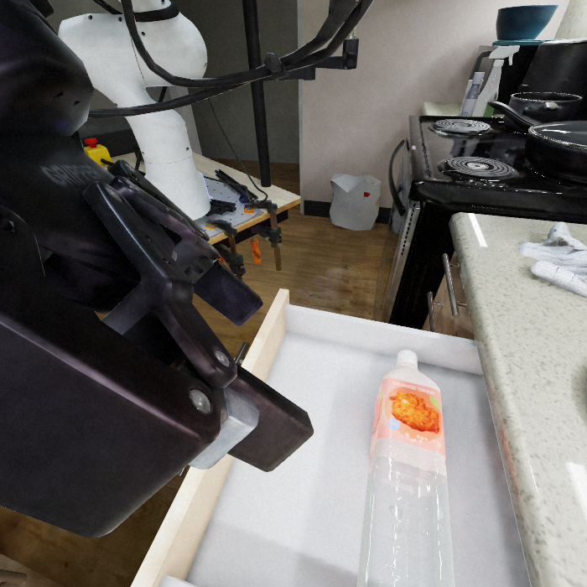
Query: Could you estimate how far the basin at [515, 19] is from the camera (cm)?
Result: 120.8 cm
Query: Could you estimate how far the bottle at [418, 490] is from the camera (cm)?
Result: 29.9 cm
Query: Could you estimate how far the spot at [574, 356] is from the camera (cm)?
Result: 35.7 cm
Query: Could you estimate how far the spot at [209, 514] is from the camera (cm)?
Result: 35.0 cm
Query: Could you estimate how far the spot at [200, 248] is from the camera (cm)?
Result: 14.4 cm
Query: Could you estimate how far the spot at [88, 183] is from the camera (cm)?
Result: 9.1 cm
